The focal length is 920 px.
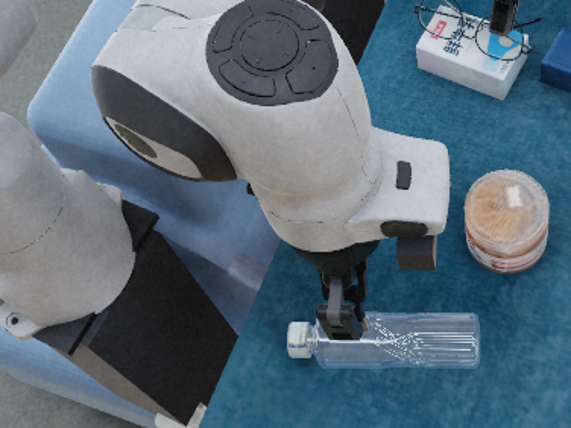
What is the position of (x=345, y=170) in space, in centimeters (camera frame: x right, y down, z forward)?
(3.7, -2.6, 55.0)

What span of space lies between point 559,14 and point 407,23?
0.568ft

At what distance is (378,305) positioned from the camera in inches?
35.71

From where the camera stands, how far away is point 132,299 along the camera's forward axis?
100.0cm

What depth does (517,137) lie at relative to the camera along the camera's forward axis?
3.151 feet

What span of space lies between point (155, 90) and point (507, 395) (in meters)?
0.473

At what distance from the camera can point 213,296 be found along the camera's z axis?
51.84 inches

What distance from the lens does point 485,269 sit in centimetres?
90.1

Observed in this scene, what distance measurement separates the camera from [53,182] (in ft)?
2.783

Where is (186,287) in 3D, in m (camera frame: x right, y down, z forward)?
(-0.114, 0.087, 1.098)

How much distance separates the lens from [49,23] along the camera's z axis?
2178mm

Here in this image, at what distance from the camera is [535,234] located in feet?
2.740
